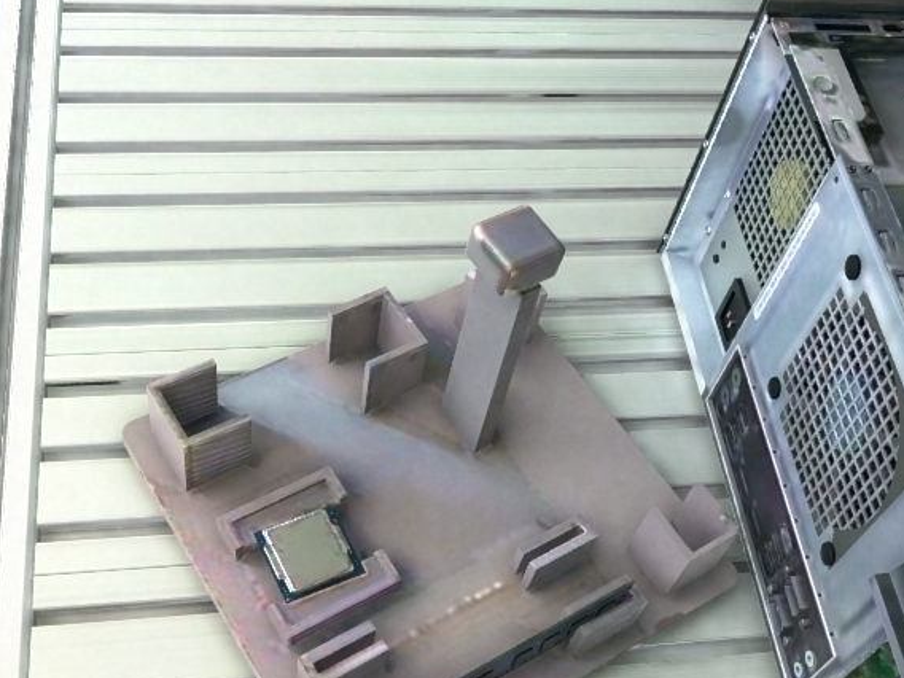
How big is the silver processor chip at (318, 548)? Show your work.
True span ~ 3.7 cm
Edge pixels: (270, 568), (348, 537)
Apparent span = sqrt((348 - 270)**2 + (568 - 537)**2) = 84 px
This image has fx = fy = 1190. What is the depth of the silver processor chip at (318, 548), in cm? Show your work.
Depth = focal length * true span / apparent span = 1190 * 3.7 / 84 = 52.4 cm
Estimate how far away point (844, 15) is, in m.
0.536
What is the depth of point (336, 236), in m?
0.648
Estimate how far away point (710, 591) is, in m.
0.547
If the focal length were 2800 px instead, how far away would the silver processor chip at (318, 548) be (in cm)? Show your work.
Depth = focal length * true span / apparent span = 2800 * 3.7 / 84 = 123.3 cm
